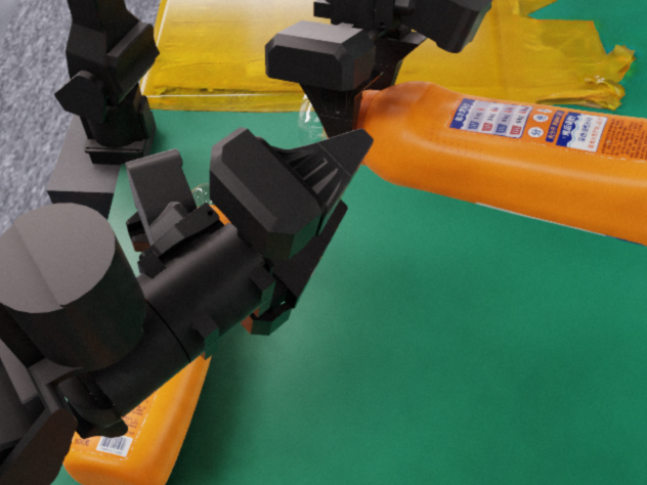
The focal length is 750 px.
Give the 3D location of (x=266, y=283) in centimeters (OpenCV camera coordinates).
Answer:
(-3.2, 2.3, 41.7)

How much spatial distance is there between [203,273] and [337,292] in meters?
0.335

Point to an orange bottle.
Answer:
[547, 158]

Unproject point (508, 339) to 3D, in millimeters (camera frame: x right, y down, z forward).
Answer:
(173, 91, 700)

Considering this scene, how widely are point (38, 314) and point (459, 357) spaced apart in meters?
0.452

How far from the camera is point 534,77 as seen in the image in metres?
0.916

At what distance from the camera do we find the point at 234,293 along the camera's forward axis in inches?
16.34

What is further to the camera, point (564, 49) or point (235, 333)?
point (564, 49)

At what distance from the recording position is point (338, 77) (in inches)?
17.90

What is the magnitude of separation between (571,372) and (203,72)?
55.2 centimetres

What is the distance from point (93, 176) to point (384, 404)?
41.0 cm

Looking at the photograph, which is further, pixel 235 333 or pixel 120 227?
pixel 120 227

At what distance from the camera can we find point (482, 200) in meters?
0.512

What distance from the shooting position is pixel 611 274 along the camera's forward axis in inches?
29.23

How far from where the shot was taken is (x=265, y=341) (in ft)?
2.301

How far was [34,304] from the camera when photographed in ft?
1.045

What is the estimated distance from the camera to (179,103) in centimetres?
89.3

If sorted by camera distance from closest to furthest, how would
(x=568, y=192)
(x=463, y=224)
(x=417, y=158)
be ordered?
(x=568, y=192)
(x=417, y=158)
(x=463, y=224)
